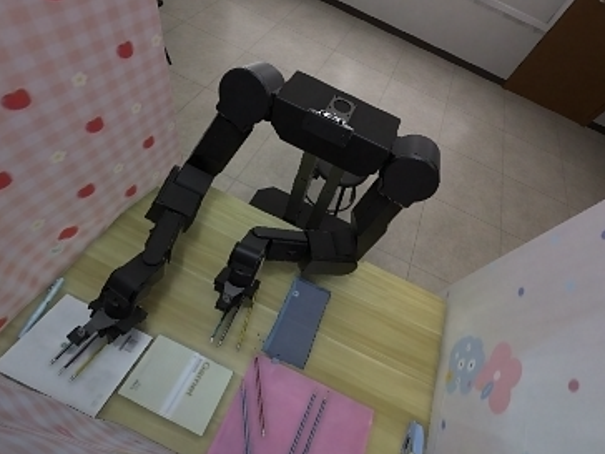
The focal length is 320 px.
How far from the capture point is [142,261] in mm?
737

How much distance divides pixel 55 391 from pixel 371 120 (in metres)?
0.892

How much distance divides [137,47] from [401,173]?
62.2 cm

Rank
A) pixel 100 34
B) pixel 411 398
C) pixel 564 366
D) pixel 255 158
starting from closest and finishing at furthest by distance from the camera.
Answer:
pixel 564 366
pixel 100 34
pixel 411 398
pixel 255 158

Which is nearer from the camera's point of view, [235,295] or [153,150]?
[235,295]

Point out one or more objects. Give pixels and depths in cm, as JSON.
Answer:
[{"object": "white book", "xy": [45, 343], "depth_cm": 82.1}, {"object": "pink document folder", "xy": [344, 423], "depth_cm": 85.6}, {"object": "blue pen pouch", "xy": [303, 303], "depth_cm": 96.6}, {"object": "cream notebook", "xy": [170, 376], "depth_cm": 83.1}]

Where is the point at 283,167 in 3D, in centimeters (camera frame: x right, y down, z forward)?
(-10.0, -43.6, 210.6)

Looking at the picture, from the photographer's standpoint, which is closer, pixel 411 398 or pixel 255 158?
pixel 411 398

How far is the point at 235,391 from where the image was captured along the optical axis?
851 millimetres

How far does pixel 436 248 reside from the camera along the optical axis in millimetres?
2034

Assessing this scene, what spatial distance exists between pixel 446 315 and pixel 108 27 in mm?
1129

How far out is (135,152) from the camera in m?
0.860

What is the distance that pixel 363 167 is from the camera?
0.682 m

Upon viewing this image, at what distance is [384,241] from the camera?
1.988 meters

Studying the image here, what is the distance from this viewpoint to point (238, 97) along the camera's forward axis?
2.172 feet

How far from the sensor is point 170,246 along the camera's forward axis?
77.4cm

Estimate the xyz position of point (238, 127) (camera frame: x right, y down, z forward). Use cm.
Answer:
(-13.4, -23.5, 70.4)

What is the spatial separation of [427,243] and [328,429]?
1.477 metres
